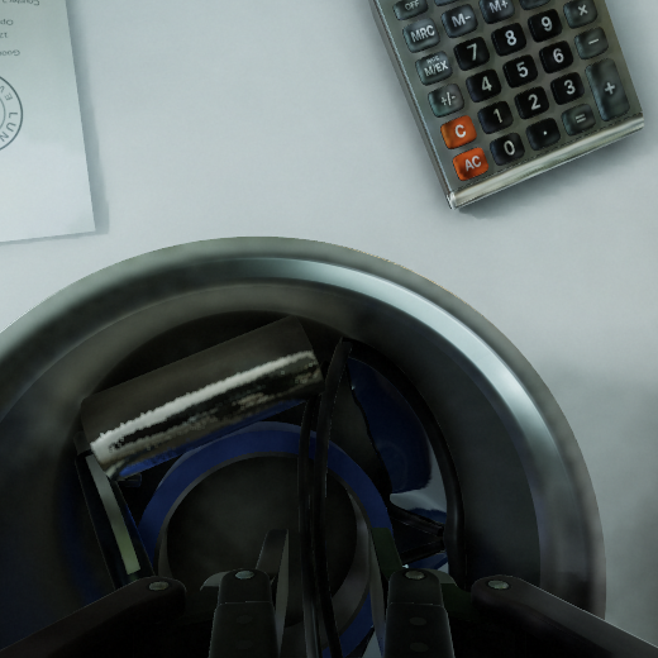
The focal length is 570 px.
the sunglasses near (397, 420) camera distance: 22 centimetres
further back: the point at (538, 624) or the silver cylinder near (152, 437): The silver cylinder near (152, 437)
range the silver cylinder near (152, 437) to the sunglasses near (397, 420): 9 centimetres
distance camera to the point at (27, 472): 18 centimetres
